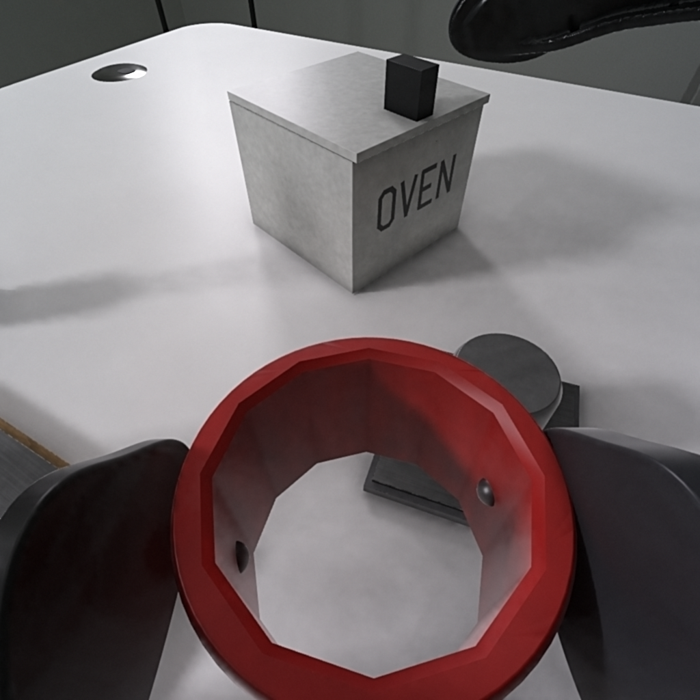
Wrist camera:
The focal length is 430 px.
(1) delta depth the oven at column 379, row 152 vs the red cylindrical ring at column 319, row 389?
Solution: Roughly 13.3 cm.
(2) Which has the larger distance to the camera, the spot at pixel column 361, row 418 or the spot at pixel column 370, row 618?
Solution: That's the spot at pixel column 370, row 618.
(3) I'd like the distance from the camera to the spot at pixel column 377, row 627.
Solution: It's roughly 16.4 cm from the lens.
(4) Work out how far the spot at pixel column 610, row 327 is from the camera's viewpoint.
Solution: Its depth is about 26.4 cm.
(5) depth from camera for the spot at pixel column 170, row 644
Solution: 16.1 cm from the camera.
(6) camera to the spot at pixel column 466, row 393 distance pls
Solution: Its depth is about 8.0 cm.
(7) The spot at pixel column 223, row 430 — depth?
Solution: Approximately 7.4 cm.
